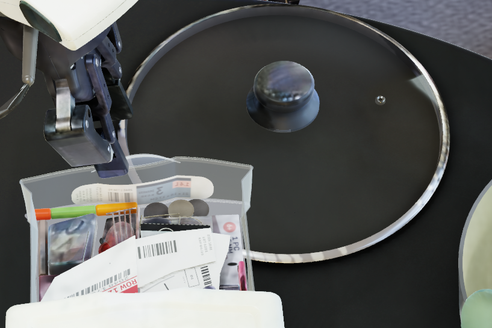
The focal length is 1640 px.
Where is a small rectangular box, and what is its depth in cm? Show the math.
Location: (77, 242)
Endpoints: (48, 244), (95, 244)
Size in the image = 95 - 48 = 47 px
True size: about 3.3 cm
Distance from the camera = focal length * true size / size in the image = 1640 * 3.3 / 47 = 115.1 cm
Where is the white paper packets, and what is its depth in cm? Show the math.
Location: (196, 251)
Endpoints: (136, 263), (213, 247)
Size in the image = sqrt((213 - 136)^2 + (263 - 247)^2) = 79 px
True size: about 5.5 cm
Distance from the camera = focal length * true size / size in the image = 1640 * 5.5 / 79 = 114.2 cm
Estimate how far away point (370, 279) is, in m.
1.276
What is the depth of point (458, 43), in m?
2.422
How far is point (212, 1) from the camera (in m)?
1.455
